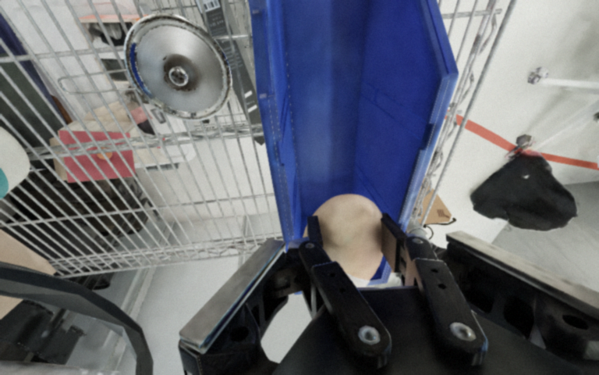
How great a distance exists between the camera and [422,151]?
0.201 meters

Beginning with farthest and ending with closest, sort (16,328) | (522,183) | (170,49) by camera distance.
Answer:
(522,183) → (16,328) → (170,49)

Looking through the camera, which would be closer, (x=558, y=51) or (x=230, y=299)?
(x=230, y=299)

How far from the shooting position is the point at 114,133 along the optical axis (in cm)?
54.3

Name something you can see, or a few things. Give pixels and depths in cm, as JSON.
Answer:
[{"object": "black bag", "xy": [534, 192], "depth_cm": 123.2}, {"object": "silver pot lid", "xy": [193, 91], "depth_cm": 24.8}]

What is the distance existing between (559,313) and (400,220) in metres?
0.185

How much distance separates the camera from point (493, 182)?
55.01 inches

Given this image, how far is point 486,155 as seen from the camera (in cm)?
132.4

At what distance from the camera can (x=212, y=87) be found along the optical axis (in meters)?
0.249

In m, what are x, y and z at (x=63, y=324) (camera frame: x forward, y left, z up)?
(0.693, 0.685, -0.398)

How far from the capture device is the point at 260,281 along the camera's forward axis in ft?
0.318

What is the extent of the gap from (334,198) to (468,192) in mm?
1710

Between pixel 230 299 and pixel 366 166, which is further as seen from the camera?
pixel 366 166

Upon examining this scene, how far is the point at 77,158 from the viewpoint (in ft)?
1.616

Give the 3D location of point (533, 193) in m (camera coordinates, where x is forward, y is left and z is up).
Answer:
(1.233, -1.211, -0.030)

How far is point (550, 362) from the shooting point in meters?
0.063

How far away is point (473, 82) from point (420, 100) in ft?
0.608

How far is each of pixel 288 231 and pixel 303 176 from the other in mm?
138
